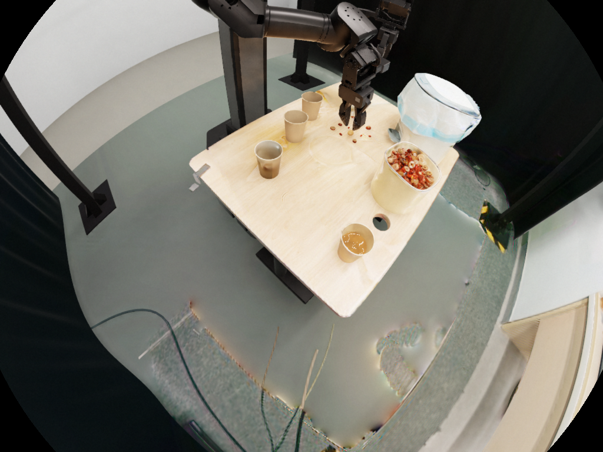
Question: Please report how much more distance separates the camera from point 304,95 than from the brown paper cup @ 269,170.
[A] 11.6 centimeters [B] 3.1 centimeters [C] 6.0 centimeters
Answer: A

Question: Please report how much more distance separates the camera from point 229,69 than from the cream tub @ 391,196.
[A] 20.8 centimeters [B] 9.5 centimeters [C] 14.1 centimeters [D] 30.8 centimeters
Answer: C

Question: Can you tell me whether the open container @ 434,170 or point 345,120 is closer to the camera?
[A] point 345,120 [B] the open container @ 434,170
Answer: B

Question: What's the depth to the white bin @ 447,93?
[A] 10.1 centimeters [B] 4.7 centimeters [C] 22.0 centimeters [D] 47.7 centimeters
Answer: D

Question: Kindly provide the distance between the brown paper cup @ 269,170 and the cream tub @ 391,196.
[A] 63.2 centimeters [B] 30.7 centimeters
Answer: B

